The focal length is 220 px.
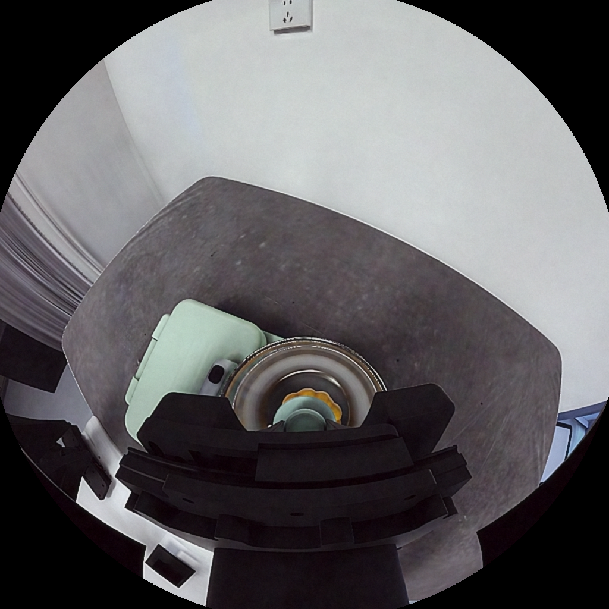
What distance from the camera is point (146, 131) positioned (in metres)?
0.557

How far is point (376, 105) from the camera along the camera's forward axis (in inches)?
10.30

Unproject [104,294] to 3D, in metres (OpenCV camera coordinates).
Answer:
(-0.560, -0.029, 0.435)

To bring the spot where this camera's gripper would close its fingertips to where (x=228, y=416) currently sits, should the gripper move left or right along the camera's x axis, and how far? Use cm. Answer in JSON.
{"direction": "left", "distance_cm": 1.9}

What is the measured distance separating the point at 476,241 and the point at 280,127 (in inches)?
20.23

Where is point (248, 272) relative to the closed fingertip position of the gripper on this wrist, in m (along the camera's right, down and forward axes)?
(-0.118, -0.156, 0.305)

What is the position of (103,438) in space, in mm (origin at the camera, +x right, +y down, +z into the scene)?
(-443, 295, 269)

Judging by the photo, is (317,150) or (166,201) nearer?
(317,150)

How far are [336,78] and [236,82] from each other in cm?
25.3

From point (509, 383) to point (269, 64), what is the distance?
0.869 metres

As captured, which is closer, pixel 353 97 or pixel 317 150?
pixel 353 97

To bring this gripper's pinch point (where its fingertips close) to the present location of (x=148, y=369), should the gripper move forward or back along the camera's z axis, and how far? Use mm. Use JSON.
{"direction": "forward", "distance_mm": 123}

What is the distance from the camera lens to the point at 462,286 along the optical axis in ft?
1.426

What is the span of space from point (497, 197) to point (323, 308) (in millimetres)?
415

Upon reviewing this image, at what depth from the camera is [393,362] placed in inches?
14.27

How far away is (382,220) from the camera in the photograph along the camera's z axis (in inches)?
19.08

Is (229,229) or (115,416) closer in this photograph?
(115,416)

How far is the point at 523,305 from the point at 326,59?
2.362ft

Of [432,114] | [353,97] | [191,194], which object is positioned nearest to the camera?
[432,114]

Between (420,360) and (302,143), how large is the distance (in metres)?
0.527

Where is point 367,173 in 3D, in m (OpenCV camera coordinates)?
(0.135, -0.281, 0.401)

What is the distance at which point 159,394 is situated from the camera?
9.90 inches

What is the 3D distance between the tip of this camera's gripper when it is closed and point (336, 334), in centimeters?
25.2

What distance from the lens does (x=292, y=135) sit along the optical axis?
0.400m

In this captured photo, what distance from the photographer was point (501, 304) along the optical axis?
1.352 ft

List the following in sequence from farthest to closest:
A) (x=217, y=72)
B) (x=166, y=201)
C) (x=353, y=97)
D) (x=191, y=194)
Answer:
(x=166, y=201), (x=191, y=194), (x=217, y=72), (x=353, y=97)

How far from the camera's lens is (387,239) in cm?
49.2
